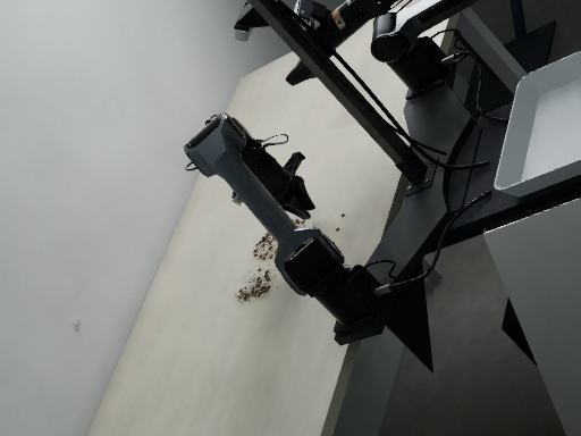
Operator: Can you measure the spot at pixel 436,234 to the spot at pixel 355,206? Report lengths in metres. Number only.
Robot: 0.33
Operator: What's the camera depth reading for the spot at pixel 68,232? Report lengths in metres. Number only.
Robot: 3.19
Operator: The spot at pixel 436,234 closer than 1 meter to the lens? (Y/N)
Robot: N
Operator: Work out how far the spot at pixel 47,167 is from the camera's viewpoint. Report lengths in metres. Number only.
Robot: 3.20
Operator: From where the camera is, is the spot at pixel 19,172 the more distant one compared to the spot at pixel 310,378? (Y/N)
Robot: Y
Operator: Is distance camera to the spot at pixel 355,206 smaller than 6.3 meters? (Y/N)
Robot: Y
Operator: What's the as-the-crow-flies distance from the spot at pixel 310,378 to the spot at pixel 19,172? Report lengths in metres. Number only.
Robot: 0.87
